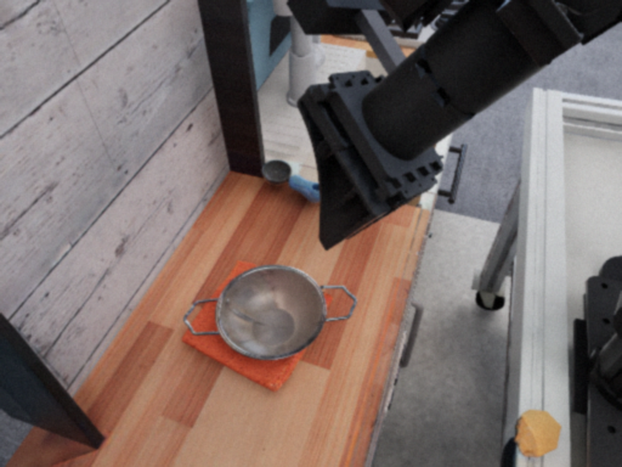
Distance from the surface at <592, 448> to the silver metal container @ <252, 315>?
29.2 centimeters
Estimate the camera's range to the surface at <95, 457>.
38.2 centimeters
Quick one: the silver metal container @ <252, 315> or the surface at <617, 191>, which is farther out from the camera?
The surface at <617, 191>
